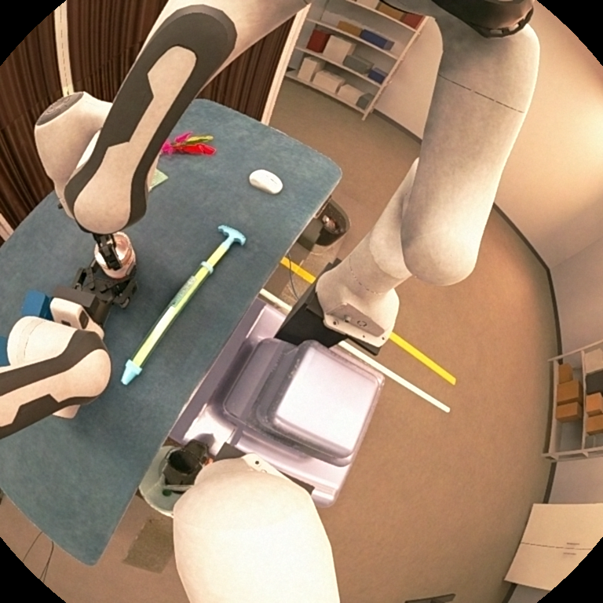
the colourful feathery ornament seen at (x=194, y=148) z distance from camera - 66.3 cm
real distance the white computer mouse seen at (x=270, y=184) to the long yellow-green rod seen at (x=204, y=272) - 32.6 cm
range the colourful feathery ornament seen at (x=194, y=148) to pixel (x=284, y=594) - 91.3 cm
farther item, the white computer mouse seen at (x=270, y=184) vs the long yellow-green rod seen at (x=204, y=272) - the white computer mouse
